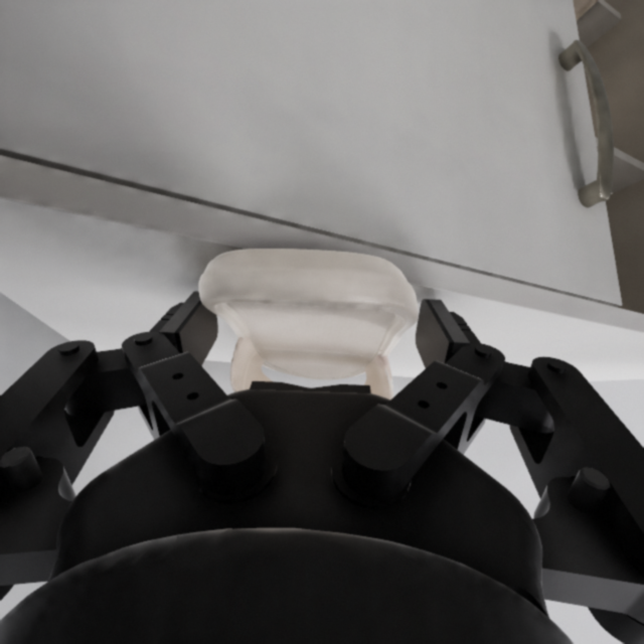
- Is the white slipper at (312, 324) farther from the camera than the spot at (601, 633), or is it the other way around?
- the spot at (601, 633)
- Any idea how far the spot at (354, 329) is from the spot at (601, 633)? Give it in centimetres. Round it.
- 80 cm
- Looking at this photo, what's the depth of the spot at (350, 310)? Give it in centimetres. Round it.
- 13 cm
- How far is the spot at (152, 312) from the white slipper at (312, 324)? Give it in centimetres. Round it.
- 9 cm
- 6 cm — is the spot at (265, 215) closer than that to the camera?
- no
- Give me the range from the camera to the spot at (404, 429). Give it in centimetres. Round it.
- 7 cm
- How much distance lies between the spot at (265, 215) and the spot at (69, 364), point to point? Give it in centimetres. Round it.
- 7 cm
- What depth does the camera see the spot at (354, 329) at? Give it in centimetres. Round it.
- 17 cm
